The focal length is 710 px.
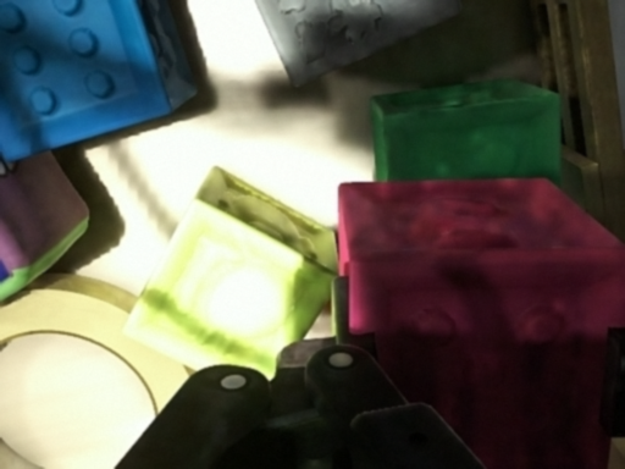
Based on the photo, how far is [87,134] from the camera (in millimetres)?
213

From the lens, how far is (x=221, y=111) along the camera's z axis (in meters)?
0.263

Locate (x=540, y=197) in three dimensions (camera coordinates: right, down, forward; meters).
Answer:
(0.054, -0.009, 0.168)

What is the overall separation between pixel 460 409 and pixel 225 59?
0.162m

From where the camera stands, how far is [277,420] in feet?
0.377

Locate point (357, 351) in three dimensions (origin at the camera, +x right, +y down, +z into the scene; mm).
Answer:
(8, 20, 123)

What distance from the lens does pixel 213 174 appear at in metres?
0.254

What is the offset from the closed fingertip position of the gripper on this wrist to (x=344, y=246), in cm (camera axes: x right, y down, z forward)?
(-2.6, -1.4, 1.0)

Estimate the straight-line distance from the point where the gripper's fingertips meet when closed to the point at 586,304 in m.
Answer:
0.039

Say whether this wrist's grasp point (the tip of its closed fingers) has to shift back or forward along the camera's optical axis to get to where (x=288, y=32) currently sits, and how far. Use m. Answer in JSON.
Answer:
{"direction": "forward", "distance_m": 0.035}

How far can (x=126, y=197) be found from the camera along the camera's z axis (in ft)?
0.895

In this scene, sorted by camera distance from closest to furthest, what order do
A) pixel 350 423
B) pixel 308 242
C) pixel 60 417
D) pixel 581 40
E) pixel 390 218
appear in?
pixel 350 423 < pixel 390 218 < pixel 581 40 < pixel 308 242 < pixel 60 417

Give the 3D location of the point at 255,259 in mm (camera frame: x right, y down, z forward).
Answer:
(-18, 8, 229)

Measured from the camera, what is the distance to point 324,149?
26.8 cm

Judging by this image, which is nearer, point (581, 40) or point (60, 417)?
point (581, 40)

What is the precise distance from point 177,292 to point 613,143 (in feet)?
0.479

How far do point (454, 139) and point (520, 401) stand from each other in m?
0.097

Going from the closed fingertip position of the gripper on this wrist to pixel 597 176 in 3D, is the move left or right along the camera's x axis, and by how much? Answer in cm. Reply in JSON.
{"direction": "right", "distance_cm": 5.6}

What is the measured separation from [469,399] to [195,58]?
0.167 metres

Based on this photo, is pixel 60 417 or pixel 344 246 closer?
pixel 344 246

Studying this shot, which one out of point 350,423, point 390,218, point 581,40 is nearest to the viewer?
point 350,423

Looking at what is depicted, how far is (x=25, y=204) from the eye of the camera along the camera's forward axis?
21.4 cm

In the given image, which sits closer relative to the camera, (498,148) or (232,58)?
(498,148)

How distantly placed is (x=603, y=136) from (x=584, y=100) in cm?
1.3

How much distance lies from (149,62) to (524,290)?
129 mm

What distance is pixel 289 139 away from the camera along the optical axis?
26.6 centimetres

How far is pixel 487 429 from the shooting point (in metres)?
0.147
